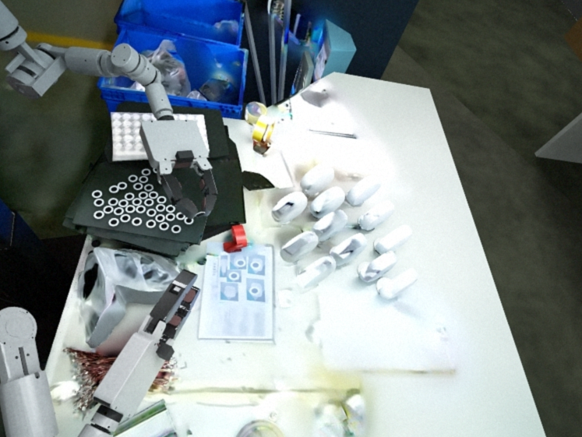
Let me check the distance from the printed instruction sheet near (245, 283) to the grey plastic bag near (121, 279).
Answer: Estimated: 0.346 m.
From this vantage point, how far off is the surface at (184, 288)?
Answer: Close to 0.758 m.
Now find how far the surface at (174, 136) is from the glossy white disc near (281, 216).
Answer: approx 0.403 m
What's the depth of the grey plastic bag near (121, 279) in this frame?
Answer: 0.908 m.
